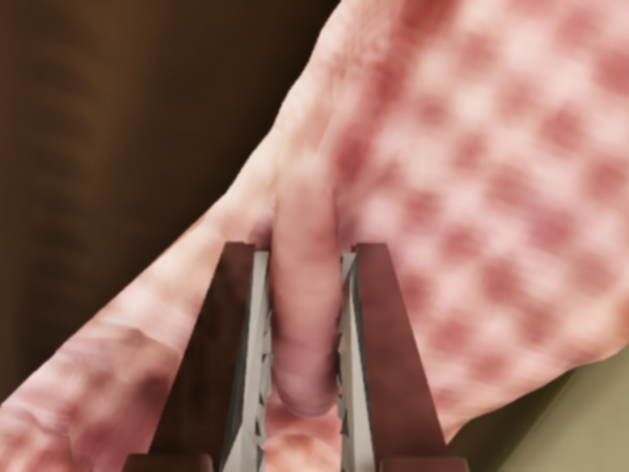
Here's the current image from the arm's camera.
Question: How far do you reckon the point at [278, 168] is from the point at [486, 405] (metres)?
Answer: Roughly 0.056 m in a straight line.

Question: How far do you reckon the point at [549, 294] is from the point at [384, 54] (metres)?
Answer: Roughly 0.042 m in a straight line.

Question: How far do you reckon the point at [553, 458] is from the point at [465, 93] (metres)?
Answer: Roughly 0.184 m in a straight line.

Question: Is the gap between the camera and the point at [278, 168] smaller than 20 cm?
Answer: Yes

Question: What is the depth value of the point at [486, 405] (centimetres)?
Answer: Around 10.5 cm.

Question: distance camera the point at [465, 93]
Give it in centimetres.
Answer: Maybe 8.3 cm.

